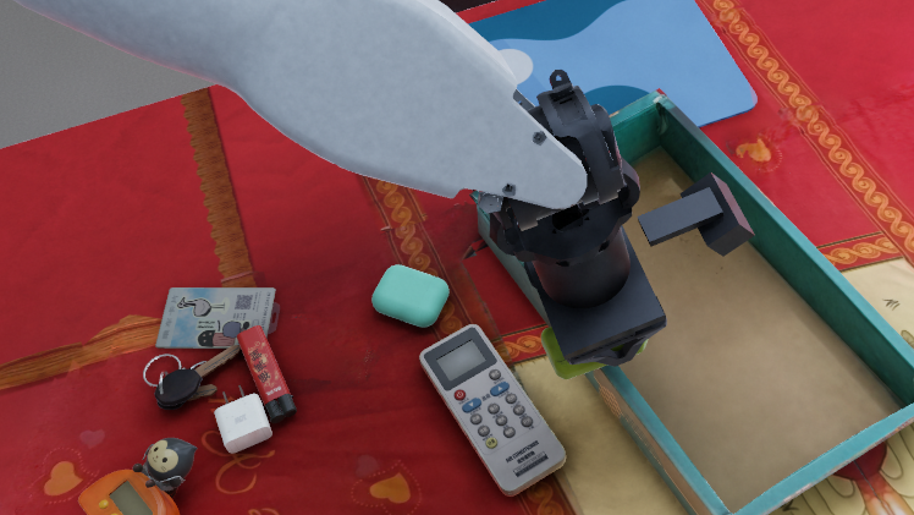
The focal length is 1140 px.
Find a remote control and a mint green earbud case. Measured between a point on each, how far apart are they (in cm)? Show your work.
Remote control: at (469, 362), depth ≈ 86.5 cm
Mint green earbud case: at (391, 300), depth ≈ 89.6 cm
Gap across the image ≈ 7.6 cm
Depth gap = 89.6 − 86.5 = 3.1 cm
Total distance = √(gap across the image² + depth gap²) = √(7.6² + 3.1²) = 8.2 cm
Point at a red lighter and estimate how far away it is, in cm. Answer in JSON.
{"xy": [249, 340], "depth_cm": 89.2}
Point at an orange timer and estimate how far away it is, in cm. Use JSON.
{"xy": [117, 498], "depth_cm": 79.6}
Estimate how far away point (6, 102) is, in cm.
211.0
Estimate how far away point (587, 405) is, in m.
0.85
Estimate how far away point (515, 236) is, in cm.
64.6
